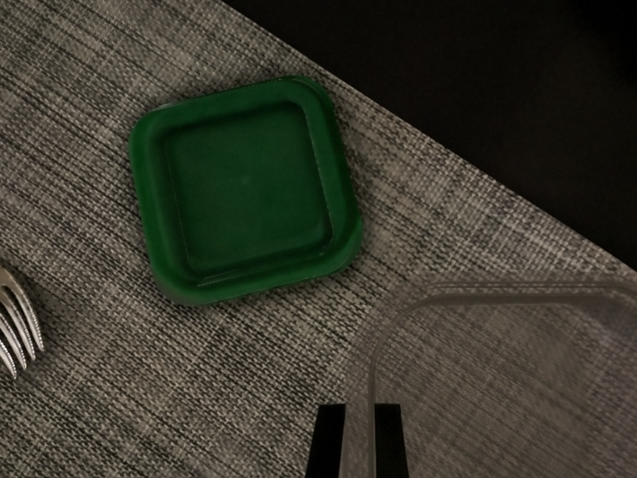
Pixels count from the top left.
[request] Compared to 5 centimeters, is the green square lid wider? (yes/no)
[reply] yes
[request] What distance is the green square lid from the camera at, in cm? Reply in plain English.
[reply] 18.0 centimeters from the camera.
